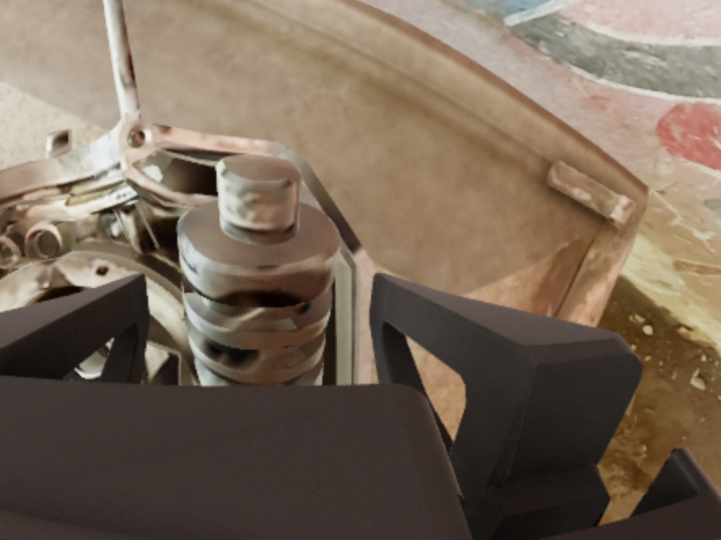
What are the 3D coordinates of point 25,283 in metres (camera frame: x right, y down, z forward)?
(-0.117, 0.006, 0.161)

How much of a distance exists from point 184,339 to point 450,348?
0.379 ft

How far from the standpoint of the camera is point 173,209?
14.5 cm

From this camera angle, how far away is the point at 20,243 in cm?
16.4

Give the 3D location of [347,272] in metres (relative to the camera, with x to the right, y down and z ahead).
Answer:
(-0.004, 0.001, 0.167)

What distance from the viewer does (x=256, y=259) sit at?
0.113 meters

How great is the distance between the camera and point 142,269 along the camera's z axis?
6.93 inches

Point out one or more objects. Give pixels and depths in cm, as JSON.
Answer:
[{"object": "shift drum", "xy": [284, 267], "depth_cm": 11.2}]

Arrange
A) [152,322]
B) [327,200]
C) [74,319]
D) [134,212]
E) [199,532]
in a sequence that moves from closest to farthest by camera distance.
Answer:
[199,532], [74,319], [327,200], [134,212], [152,322]

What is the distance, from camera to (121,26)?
15.9cm

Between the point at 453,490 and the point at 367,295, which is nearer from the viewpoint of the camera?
the point at 453,490

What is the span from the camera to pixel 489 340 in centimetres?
7.5

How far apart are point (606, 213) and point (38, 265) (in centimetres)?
27.9

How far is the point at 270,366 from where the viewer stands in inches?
5.17

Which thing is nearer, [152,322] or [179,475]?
[179,475]

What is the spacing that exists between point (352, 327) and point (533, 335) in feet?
0.316

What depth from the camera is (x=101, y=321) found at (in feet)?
0.298
